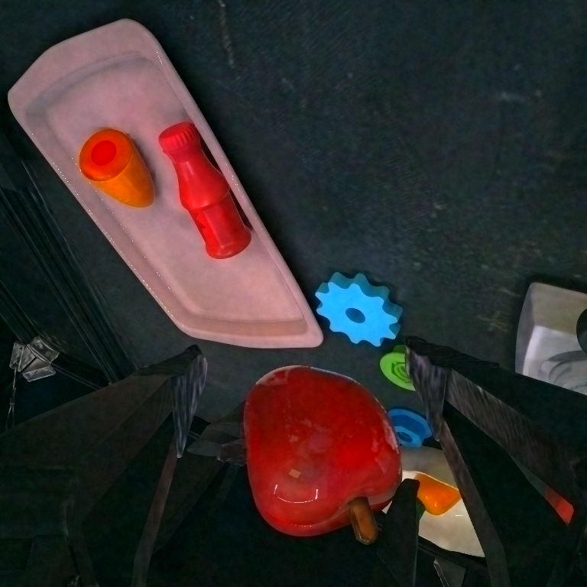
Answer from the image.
Does the light blue gear near column 343, row 307 appear closer to the camera than point column 270, row 393 in this picture?
a) No
b) Yes
-> a) No
What's the z-distance of the red cylindrical toy near column 224, row 221 from the camera?
a) 26.9 centimeters
b) 37.7 centimeters
-> a) 26.9 centimeters
What depth would a depth sensor at the camera report for the red toy apple near column 304, row 426?
a) 14.9 centimeters
b) 32.2 centimeters
c) 47.3 centimeters
d) 21.9 centimeters
-> a) 14.9 centimeters
Pick the farther one: point column 345, row 173 or point column 444, row 121.
a) point column 345, row 173
b) point column 444, row 121
-> a) point column 345, row 173
